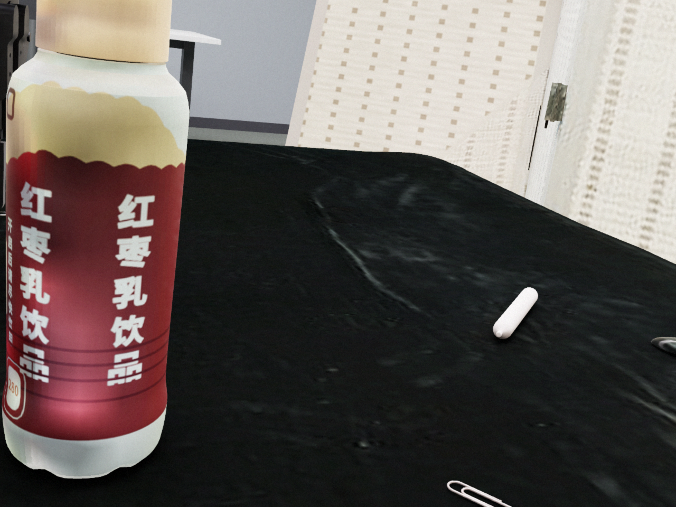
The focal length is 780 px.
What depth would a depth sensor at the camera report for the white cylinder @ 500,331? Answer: 442 mm.
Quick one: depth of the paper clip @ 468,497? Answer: 288 mm.
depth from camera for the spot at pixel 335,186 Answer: 814 mm.
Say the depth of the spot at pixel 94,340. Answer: 252 mm.
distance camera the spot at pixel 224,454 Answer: 297 mm.
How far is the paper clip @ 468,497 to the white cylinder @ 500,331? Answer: 167 mm.
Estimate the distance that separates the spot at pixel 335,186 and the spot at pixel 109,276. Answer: 577 mm.
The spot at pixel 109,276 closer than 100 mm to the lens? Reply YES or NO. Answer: NO.
